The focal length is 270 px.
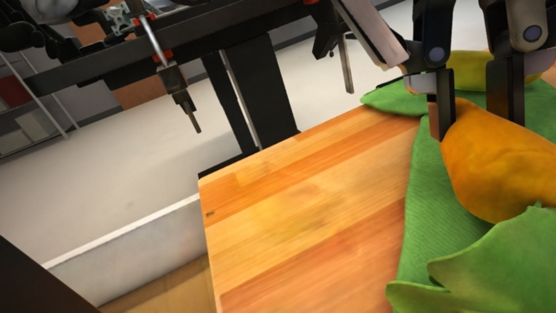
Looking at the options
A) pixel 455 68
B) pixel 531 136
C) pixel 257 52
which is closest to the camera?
pixel 531 136

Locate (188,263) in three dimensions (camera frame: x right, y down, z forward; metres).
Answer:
(-0.094, 0.112, 0.282)

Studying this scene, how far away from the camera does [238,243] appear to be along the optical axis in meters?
0.175

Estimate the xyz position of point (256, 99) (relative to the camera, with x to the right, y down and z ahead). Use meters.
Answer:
(-0.041, -0.109, 0.512)

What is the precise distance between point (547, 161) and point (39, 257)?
177.6 cm

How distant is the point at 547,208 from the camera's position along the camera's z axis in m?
0.091

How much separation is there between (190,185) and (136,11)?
1.204 m

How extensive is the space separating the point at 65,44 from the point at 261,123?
44.7 cm

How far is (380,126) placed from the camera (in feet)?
0.798

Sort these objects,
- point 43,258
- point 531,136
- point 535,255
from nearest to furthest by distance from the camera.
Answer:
point 535,255 < point 531,136 < point 43,258

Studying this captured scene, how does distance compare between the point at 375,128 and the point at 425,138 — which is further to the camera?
the point at 375,128

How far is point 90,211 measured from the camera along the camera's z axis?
4.980ft

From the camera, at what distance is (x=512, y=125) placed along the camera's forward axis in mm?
110

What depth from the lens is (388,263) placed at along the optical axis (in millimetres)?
133

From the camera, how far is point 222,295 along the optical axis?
0.146 meters

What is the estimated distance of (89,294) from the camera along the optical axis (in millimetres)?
260

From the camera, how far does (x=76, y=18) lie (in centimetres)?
49.0

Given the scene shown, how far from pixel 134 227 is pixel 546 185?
279 millimetres

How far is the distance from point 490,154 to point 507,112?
4.3 centimetres

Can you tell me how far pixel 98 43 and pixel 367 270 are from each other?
699mm

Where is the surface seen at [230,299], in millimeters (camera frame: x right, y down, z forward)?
(-25, 76, 142)

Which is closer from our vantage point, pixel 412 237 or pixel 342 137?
pixel 412 237

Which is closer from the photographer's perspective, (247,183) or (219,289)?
(219,289)
